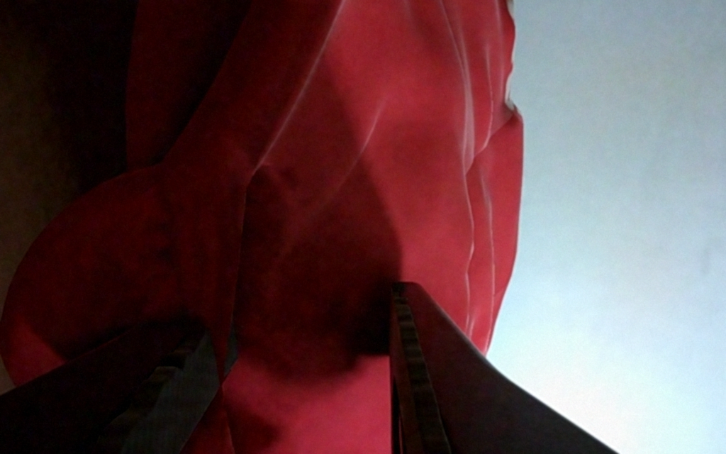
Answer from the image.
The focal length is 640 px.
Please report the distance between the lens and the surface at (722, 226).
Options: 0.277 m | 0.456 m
0.456 m
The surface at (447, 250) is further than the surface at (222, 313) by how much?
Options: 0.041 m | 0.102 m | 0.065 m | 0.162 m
0.041 m
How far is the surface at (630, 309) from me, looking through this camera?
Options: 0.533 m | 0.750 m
0.533 m
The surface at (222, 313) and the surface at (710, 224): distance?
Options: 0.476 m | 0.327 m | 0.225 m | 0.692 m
0.476 m
